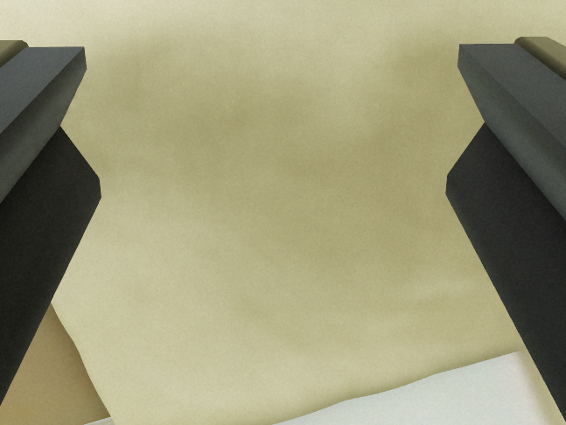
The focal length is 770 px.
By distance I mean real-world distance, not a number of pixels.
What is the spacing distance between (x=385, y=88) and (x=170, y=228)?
0.062 m

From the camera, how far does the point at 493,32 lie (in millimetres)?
170

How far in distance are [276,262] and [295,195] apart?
19mm

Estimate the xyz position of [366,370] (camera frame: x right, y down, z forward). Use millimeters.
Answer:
(22, 42, 204)

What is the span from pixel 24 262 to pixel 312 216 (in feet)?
0.369

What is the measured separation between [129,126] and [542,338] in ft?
0.414

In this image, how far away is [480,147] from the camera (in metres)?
0.104

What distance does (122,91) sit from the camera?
17.5 centimetres

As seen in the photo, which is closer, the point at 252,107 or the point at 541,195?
the point at 541,195

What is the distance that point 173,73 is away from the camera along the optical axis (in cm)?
17.3

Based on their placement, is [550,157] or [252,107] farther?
[252,107]

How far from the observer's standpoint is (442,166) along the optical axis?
0.182 m

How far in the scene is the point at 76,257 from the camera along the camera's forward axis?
0.192 m

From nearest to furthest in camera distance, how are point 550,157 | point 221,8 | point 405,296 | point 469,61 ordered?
point 550,157 < point 469,61 < point 221,8 < point 405,296

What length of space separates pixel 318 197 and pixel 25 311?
11.5cm

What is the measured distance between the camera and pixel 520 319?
0.255 ft

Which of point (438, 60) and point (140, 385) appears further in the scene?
point (140, 385)

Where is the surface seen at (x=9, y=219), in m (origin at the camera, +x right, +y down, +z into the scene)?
(-0.029, 0.001, 0.082)

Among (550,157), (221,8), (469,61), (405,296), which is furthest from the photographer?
(405,296)

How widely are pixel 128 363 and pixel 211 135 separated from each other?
6.8cm

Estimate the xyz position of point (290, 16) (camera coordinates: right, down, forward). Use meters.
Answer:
(0.002, -0.043, 0.169)

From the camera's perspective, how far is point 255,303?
0.198 meters

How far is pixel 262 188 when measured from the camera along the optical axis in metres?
0.185
